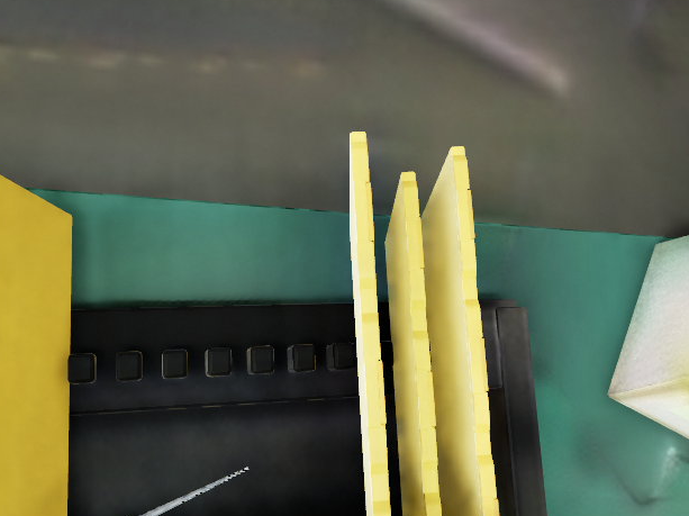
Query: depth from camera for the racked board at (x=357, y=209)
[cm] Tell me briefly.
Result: About 16.9 cm from the camera.
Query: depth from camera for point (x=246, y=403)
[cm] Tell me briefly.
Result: About 27.7 cm from the camera.
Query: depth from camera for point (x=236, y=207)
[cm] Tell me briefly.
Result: About 31.4 cm from the camera.
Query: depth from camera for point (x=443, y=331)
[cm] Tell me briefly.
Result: About 24.6 cm from the camera.
